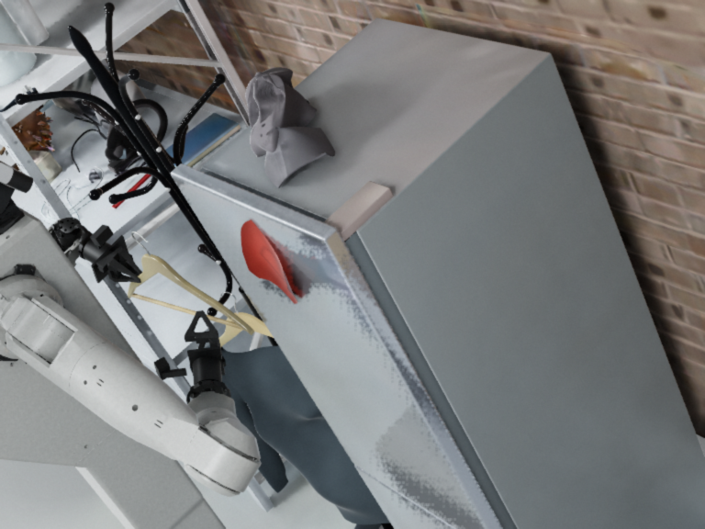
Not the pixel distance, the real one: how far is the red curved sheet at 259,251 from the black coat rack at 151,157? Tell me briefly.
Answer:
Straight line: 0.53 metres.
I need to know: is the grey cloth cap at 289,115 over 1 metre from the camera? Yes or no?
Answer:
yes
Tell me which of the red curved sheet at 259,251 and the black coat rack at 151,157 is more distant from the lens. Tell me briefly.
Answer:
I'd go with the black coat rack.
